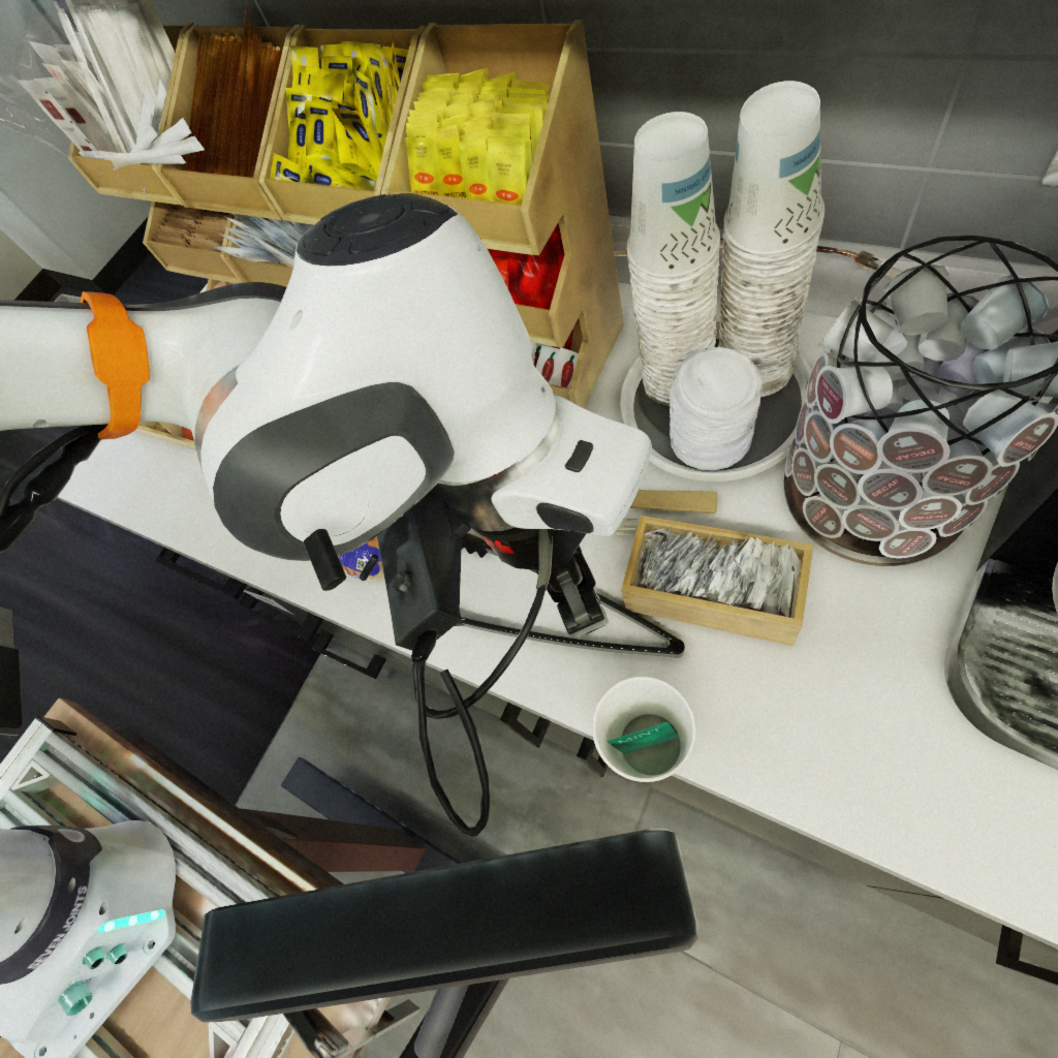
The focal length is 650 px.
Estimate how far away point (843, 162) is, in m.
0.680
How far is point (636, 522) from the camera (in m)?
0.773
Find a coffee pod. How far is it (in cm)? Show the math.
Location: (831, 381)
Edges: (829, 365), (847, 416)
Size in the image = sqrt((847 - 829)**2 + (416 - 365)**2) = 54 px
True size ~ 4.5 cm
Depth = focal length * true size / size in the image = 650 * 4.5 / 54 = 54.2 cm
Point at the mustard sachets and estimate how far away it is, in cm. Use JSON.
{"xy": [448, 104], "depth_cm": 62.9}
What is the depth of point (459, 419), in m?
0.316
